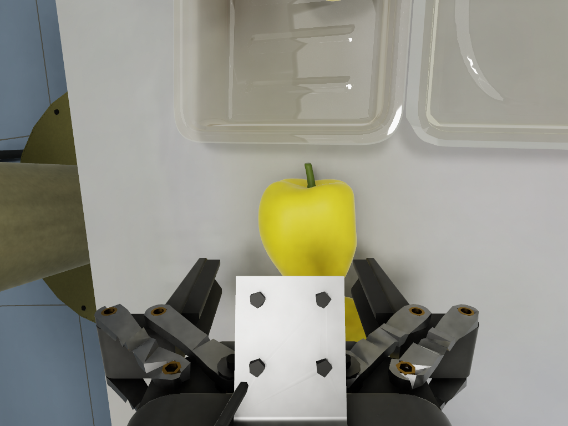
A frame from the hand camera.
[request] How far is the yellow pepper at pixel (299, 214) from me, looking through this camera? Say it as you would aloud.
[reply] Twenty-four centimetres.
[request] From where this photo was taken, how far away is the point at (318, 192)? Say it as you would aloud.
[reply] Twenty-four centimetres.
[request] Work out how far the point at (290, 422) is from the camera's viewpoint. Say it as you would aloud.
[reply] Nine centimetres.
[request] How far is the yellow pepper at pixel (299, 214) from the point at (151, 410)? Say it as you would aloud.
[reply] Sixteen centimetres.
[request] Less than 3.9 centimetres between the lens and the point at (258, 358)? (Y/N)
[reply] N.
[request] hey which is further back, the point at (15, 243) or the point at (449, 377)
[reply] The point at (15, 243).
